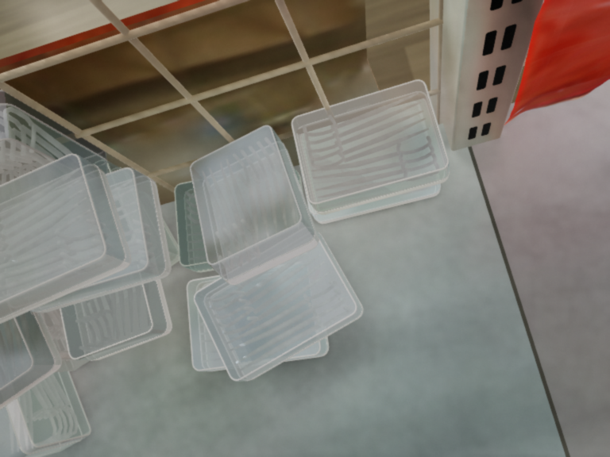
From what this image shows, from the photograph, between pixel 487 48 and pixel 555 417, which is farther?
pixel 555 417

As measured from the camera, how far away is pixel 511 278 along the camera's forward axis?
0.323m

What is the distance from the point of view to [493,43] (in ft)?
0.749

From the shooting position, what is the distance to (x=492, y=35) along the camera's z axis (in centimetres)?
22.2

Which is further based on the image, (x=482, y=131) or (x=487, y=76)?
(x=482, y=131)

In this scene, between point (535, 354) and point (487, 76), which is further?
point (535, 354)

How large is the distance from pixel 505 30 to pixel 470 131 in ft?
0.335

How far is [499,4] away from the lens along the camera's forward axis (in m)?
0.202

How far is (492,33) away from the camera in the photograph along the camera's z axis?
22.1 centimetres

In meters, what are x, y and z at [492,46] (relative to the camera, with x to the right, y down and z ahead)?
(0.079, -0.077, 0.231)

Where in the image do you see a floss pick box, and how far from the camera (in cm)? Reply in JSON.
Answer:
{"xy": [355, 155], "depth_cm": 30.7}

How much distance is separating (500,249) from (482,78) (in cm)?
11.3

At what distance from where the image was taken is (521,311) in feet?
1.042

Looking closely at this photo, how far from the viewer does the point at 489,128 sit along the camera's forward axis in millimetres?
321

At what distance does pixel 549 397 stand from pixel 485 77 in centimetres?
17.9

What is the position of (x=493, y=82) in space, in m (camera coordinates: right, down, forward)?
(0.091, -0.070, 0.263)

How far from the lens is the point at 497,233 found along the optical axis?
330 mm
